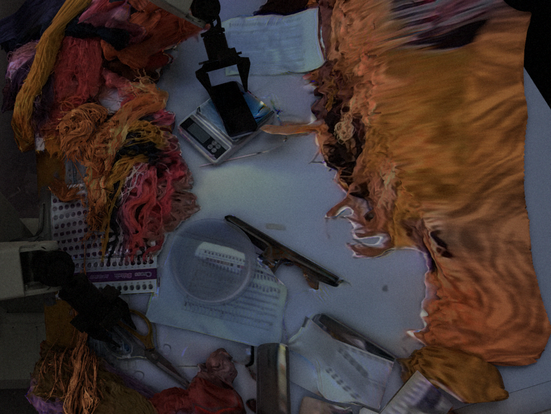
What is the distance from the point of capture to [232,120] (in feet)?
4.152

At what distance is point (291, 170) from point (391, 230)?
0.960 ft

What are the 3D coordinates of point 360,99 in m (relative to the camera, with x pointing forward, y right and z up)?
(1.262, 0.217, 0.276)

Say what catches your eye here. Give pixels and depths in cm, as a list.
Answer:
- clear plastic bowl [193, 282]: 110.5 cm
- white printed paper [324, 370]: 101.5 cm
- dark brown clip [283, 253]: 113.0 cm
- black smartphone [226, 95]: 130.2 cm

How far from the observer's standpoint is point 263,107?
4.278ft

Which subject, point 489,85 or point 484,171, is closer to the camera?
point 484,171

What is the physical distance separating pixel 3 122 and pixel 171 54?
104.7 centimetres

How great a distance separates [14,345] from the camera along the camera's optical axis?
141.3 cm

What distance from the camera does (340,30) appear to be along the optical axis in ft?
4.647

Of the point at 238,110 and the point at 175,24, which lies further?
the point at 175,24

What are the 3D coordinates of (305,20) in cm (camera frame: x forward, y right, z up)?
(147.4, 9.0, 55.9)

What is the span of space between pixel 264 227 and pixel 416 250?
37.1 cm

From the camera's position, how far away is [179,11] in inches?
45.87

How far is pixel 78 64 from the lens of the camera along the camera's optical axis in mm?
1276

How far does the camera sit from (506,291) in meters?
1.146

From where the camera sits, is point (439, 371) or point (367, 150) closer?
point (439, 371)

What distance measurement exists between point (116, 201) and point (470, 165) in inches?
35.24

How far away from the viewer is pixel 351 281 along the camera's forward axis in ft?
3.740
